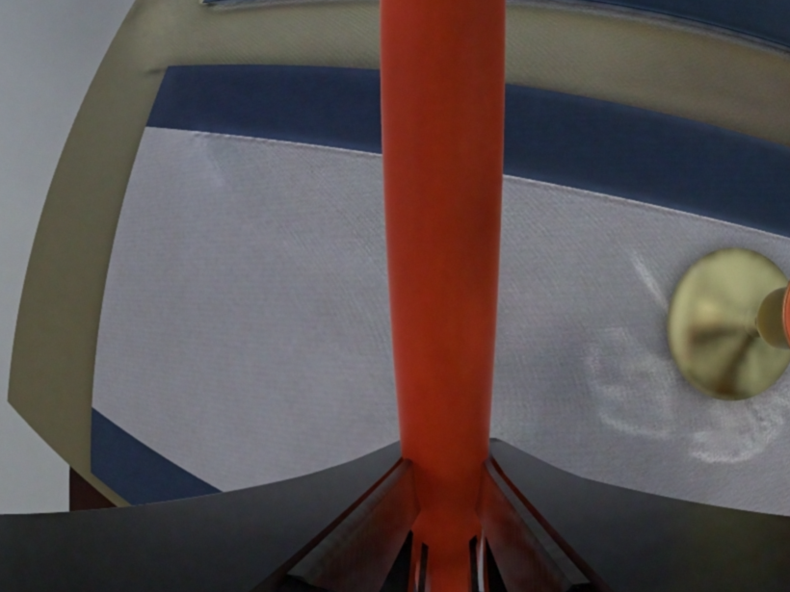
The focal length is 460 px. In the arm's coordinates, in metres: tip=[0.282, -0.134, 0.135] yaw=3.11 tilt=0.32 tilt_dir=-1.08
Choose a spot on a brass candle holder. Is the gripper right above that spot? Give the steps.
Brass candle holder: at (743, 340)
Where the gripper would land: (496, 391)
Error right in the picture ≈ 0.108 m
Error up in the picture ≈ 0.017 m
Picture right, in the arm's axes = (cos(yaw), sin(yaw)) = (cos(3.11), sin(3.11)) = (-1.000, 0.032)
Picture up, in the arm's axes = (-sin(yaw), cos(yaw)) = (-0.032, -1.000)
Move = error right × picture right + error up × picture up = 0.108 × (-1.000, 0.032) + 0.017 × (-0.032, -1.000) = (-0.109, -0.014) m
Target = tip + move = (0.282, -0.134) + (-0.109, -0.014) = (0.173, -0.148) m
Distance to move = √((-0.109)² + (-0.014)²) = 0.110 m
Lined up (within 0.02 m)? 0.110 ≥ 0.02, so no
